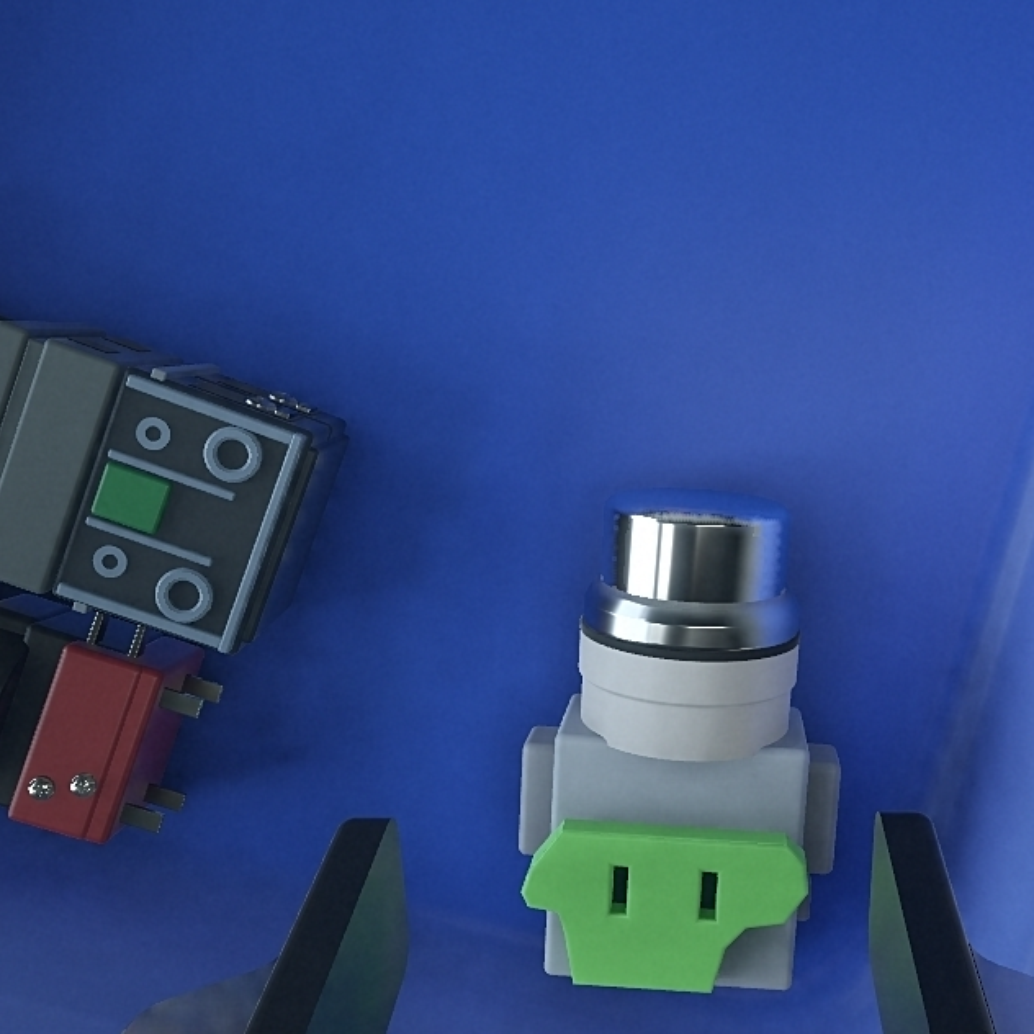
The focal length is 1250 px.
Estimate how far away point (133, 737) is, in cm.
17.0
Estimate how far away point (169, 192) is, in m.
0.183
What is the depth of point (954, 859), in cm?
18.6
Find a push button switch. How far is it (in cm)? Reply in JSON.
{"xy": [133, 509], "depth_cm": 15.9}
